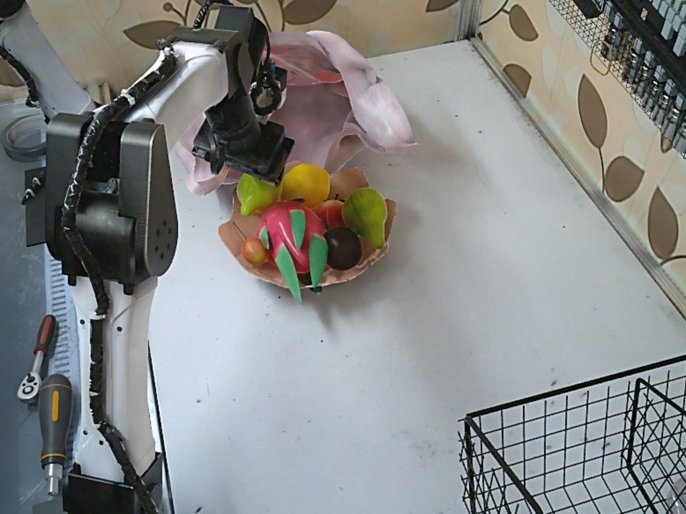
Q: How far does the red dragon fruit seen at <297, 247> lie from the point of view of this shot?
A: 95.2 cm
Q: From where this photo was taken, how far away is the green pear seen at <367, 203>?
A: 98.8 cm
Q: the depth at the spot at <307, 188>?
A: 103.4 cm
Q: Depth ordering question: the spot at <674, 80> in front of the spot at <225, 253> relative to the camera? (Y/N)
A: Y
Q: How far apart are the red dragon fruit seen at <297, 247> and the spot at <307, 188> in real space, point to point?
A: 11.8 cm
Q: Straight-line distance, the spot at <187, 227> to the green pear seen at <367, 203>?
A: 29.4 cm
Q: Any idea how far the spot at <436, 387> is from the spot at <582, 272>?
A: 29.0 cm
